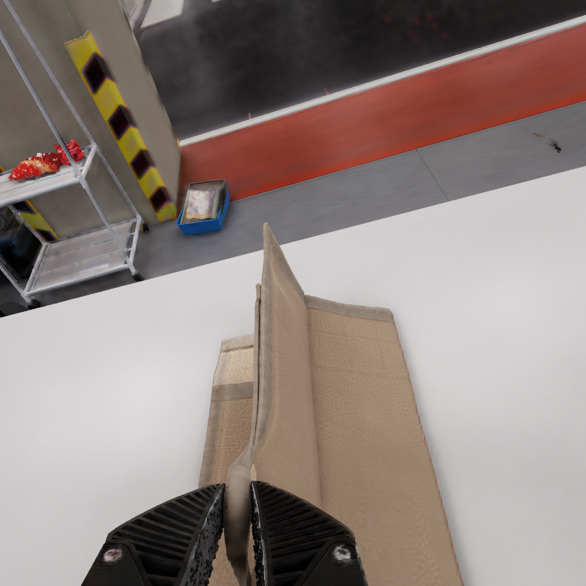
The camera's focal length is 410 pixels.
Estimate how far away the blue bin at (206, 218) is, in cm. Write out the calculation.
Real size ≈ 25.4 cm
Edges: (199, 181), (205, 232)
Apparent size = √((205 − 199)² + (232 − 181)²) = 51 px
Distance = focal length × real size ÷ apparent size = 410 × 25.4 ÷ 51 = 204.2 cm
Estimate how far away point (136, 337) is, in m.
0.432
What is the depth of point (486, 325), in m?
0.338
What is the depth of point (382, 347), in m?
0.324
